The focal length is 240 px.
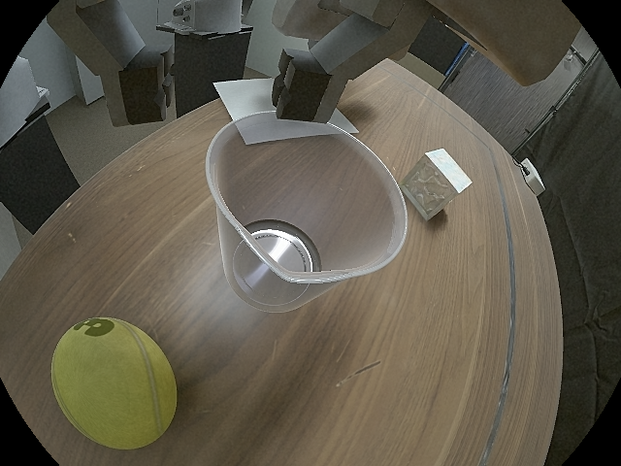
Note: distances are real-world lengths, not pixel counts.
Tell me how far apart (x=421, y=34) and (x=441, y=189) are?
187.8cm

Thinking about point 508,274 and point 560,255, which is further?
point 560,255

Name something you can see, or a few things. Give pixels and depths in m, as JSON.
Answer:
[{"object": "white power strip", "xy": [535, 186], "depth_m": 0.515}, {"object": "yellow tennis ball", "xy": [123, 394], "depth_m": 0.052}, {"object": "clear cup", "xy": [270, 173], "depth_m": 0.128}, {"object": "white cube", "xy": [438, 179], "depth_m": 0.210}]

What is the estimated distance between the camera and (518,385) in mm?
166

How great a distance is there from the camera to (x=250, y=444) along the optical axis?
3.86 inches

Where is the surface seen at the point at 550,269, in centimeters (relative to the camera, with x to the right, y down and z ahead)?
(54.9, 8.3, 33.3)

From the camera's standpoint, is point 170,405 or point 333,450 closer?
point 170,405

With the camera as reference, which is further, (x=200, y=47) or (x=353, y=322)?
(x=200, y=47)

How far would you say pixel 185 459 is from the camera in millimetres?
79

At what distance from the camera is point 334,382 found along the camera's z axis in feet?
0.437

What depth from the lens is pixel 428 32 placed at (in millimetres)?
1143

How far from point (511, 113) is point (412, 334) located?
6.993 feet

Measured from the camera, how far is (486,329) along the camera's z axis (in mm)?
192

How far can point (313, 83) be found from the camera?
50mm

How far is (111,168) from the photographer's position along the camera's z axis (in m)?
0.154

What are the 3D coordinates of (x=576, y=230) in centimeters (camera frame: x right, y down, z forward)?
(67.2, -0.6, 31.8)

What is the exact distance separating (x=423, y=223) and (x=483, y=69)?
6.381ft

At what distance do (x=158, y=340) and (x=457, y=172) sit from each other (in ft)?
0.990
